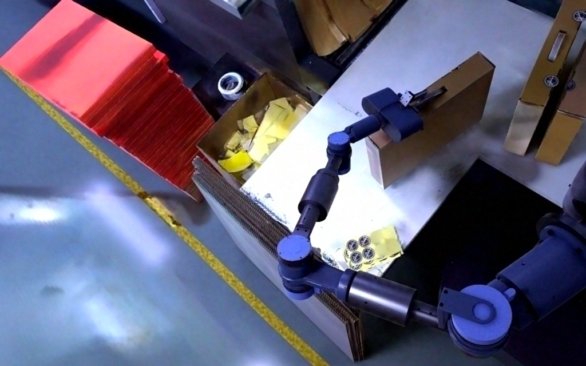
[request] Compare the depth of the flat carton at pixel (266, 236) and pixel (282, 301). Which is farther?
[reply] Pixel (282, 301), by depth.
[request] Along the camera's depth axis, how much farther is pixel (325, 75) than the brown cardboard box at pixel (530, 100)? Round it.
[reply] Pixel (325, 75) is 0.5 metres farther back.
[request] Checking: how far is the brown cardboard box at pixel (530, 100) from the flat carton at pixel (266, 236)? Round it.
[reply] Roughly 0.9 metres.
[request] What's the length of the vector from pixel (349, 163) to pixel (309, 67)? Round it.
[reply] Roughly 0.8 metres in a straight line.
[request] Depth comparison between pixel (349, 163) and pixel (397, 307): which is farther?
[reply] Pixel (349, 163) is deeper.
